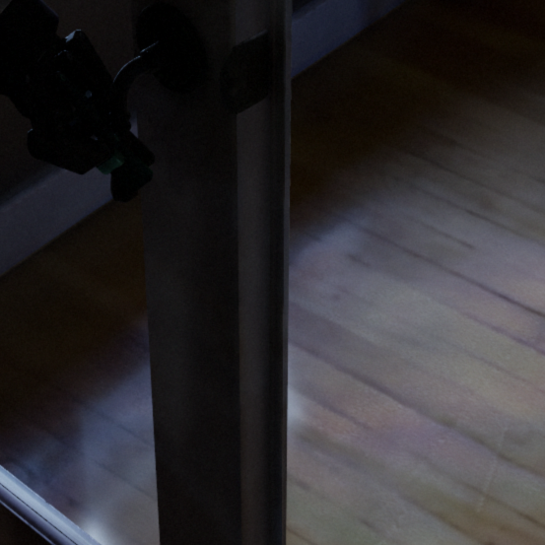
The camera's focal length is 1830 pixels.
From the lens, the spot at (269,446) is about 151 centimeters away.
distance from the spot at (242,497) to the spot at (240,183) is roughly 33 centimeters
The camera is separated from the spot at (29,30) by 121 centimeters.
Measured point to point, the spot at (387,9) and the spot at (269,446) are 161 centimeters apart.
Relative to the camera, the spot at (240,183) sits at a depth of 131 centimeters.
